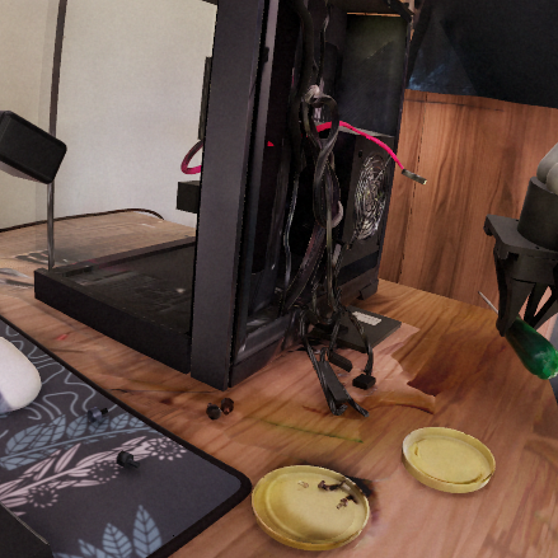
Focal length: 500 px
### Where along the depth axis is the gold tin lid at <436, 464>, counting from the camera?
Roughly 32 centimetres

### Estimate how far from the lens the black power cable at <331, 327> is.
Roughly 49 centimetres

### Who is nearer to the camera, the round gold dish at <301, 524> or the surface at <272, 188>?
The round gold dish at <301, 524>

